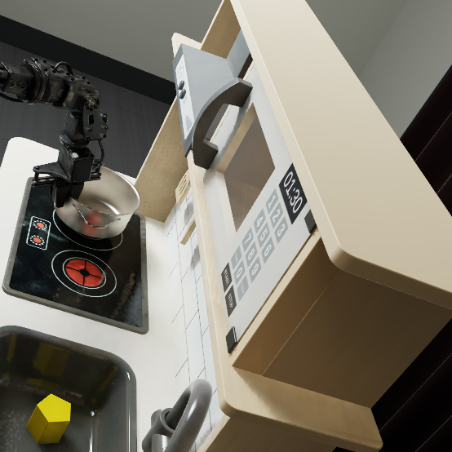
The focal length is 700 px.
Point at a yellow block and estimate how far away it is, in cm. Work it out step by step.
Location: (47, 429)
Edge pixels: (38, 443), (60, 398)
Size in pixels = sqrt((60 - 38)^2 + (443 - 398)^2) = 50 px
Real size ≈ 5.4 cm
Distance from the camera = focal length * real size / size in pixels = 700 * 5.4 / 50 = 75.6 cm
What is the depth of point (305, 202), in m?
0.459
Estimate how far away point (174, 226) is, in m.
1.080
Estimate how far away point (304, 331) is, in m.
0.469
